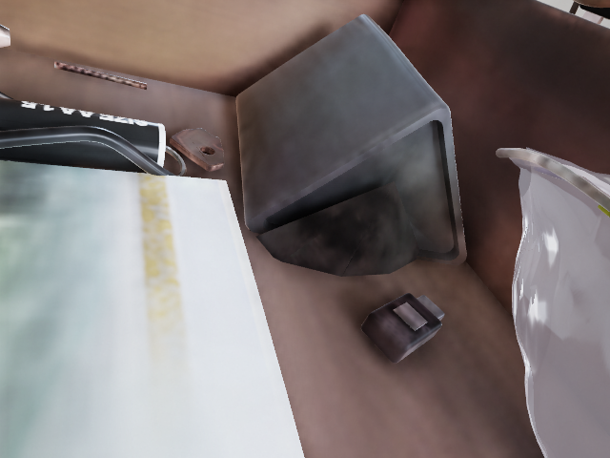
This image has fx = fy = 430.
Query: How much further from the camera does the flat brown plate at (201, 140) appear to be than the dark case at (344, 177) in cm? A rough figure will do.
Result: Depth difference is 2 cm.
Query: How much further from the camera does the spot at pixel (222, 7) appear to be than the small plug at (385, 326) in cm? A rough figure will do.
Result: Depth difference is 7 cm.
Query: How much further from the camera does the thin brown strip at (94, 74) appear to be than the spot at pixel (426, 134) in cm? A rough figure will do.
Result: Depth difference is 4 cm.
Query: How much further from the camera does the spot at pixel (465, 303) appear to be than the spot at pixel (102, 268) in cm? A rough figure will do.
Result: Depth difference is 4 cm.
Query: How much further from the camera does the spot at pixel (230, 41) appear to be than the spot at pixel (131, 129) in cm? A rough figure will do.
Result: Depth difference is 6 cm.
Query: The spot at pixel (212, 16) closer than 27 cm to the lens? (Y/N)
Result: Y
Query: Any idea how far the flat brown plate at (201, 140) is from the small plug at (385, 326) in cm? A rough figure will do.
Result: It comes to 8 cm.
